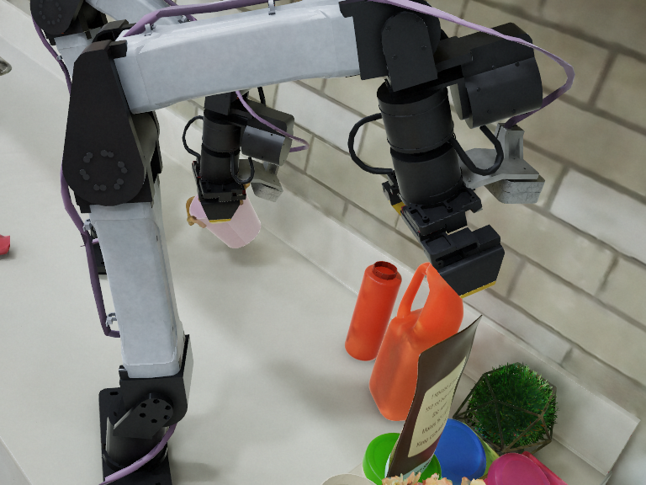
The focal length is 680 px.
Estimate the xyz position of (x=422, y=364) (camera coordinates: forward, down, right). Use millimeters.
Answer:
(617, 111, 91)

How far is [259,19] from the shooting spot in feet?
1.659

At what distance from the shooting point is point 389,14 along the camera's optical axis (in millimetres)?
496

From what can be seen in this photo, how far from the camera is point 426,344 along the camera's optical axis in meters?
0.841

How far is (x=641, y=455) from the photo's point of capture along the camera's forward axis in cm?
87.3

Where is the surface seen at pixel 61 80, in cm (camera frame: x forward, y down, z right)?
(169.8, -40.6, -65.4)

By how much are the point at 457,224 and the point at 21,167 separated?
0.991 metres

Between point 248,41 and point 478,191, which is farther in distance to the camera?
point 478,191

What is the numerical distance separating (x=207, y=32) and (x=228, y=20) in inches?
0.77

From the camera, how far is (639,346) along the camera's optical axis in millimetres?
839

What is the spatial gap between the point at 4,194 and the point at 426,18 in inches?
37.13

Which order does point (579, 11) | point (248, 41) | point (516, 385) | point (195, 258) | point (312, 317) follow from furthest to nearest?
point (195, 258)
point (312, 317)
point (516, 385)
point (579, 11)
point (248, 41)

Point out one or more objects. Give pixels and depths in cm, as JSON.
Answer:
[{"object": "brown coffee pouch", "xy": [432, 385], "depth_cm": 64.3}, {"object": "red bottle", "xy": [374, 310], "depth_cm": 94.8}, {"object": "green plant ball", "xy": [520, 404], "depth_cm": 86.2}]

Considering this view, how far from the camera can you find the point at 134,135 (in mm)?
519

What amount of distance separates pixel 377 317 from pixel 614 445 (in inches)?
13.77

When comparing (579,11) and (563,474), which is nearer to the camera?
(579,11)

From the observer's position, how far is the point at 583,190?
2.762ft

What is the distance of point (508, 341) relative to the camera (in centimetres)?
95.9
